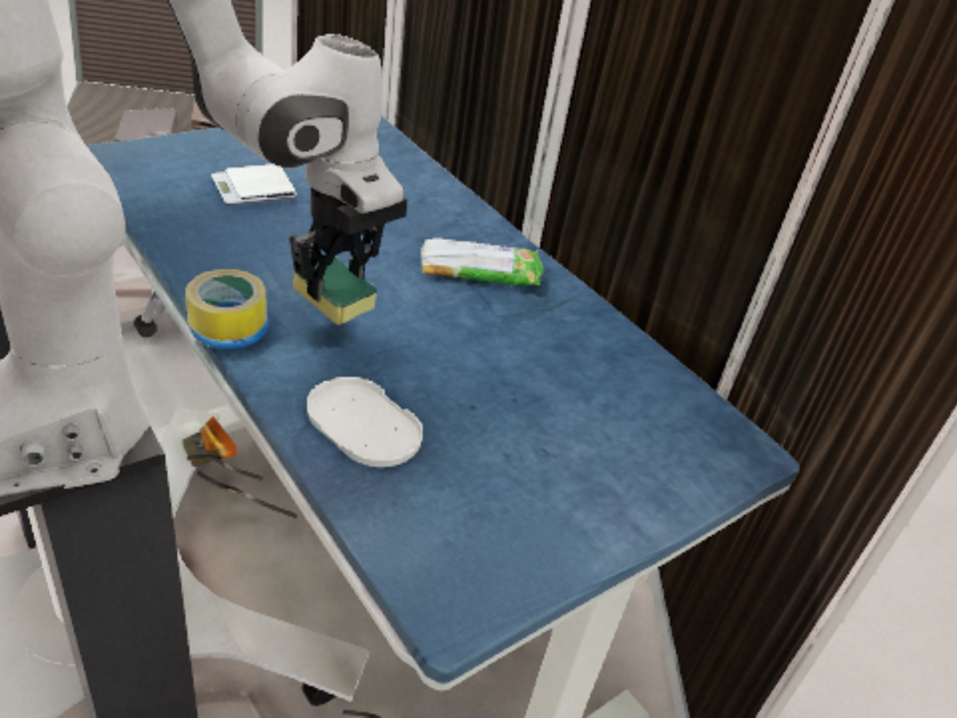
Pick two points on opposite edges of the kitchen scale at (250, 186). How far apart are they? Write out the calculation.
Real span ≈ 12.0 cm
Edges: (217, 189), (288, 181)
Span in pixels = √((288 - 217)² + (189 - 181)²) = 71 px
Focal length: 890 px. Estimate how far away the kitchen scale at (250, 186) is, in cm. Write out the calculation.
Depth = focal length × real span / span in pixels = 890 × 12.0 / 71 = 150.4 cm
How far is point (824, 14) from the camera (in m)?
1.227
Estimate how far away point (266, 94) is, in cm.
96.4
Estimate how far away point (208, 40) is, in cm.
97.8
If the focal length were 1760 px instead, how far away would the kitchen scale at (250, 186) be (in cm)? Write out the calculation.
Depth = focal length × real span / span in pixels = 1760 × 12.0 / 71 = 297.5 cm
